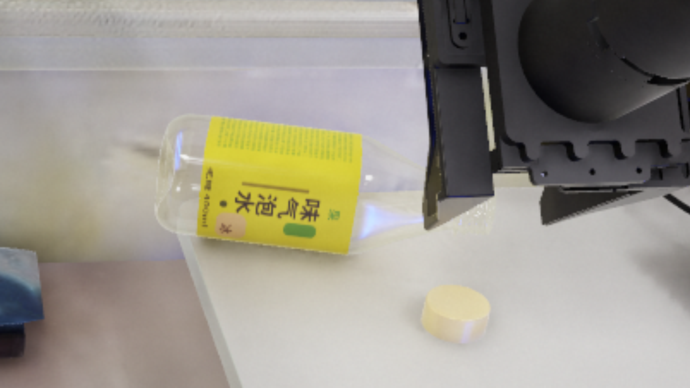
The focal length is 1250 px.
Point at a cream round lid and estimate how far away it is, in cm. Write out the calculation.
Position in the image: (467, 320)
Opposite edges: (424, 306), (487, 321)
Apparent size = sqrt((487 - 424)**2 + (321 - 306)**2) = 65 px
Actual size ~ 3.1 cm
Depth = focal length * actual size / apparent size = 1250 * 3.1 / 65 = 59.6 cm
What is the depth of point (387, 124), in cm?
72.3
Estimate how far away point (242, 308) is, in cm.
61.5
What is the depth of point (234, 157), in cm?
63.2
